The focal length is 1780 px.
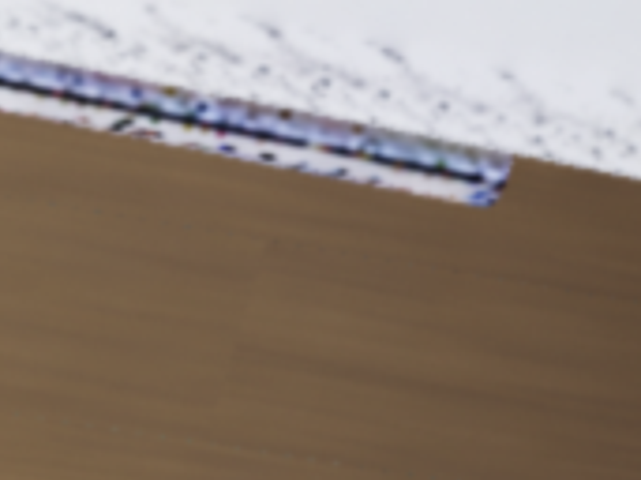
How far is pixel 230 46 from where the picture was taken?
0.444 ft

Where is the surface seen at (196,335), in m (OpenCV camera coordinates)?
(-0.078, 0.061, 1.137)

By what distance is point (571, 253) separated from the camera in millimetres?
1146

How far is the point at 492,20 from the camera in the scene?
0.137 m

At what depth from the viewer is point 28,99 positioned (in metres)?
0.207

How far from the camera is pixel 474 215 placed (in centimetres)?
112.4

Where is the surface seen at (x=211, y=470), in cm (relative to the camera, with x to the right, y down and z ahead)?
(-7.2, 15.4, 118.8)

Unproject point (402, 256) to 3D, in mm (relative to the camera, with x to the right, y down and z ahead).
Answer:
(51, 11, 1131)

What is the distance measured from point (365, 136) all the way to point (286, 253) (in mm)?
903

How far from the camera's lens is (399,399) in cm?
118.1

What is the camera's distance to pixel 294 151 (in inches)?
8.48

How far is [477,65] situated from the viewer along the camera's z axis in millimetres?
139

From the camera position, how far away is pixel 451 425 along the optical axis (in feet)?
3.924
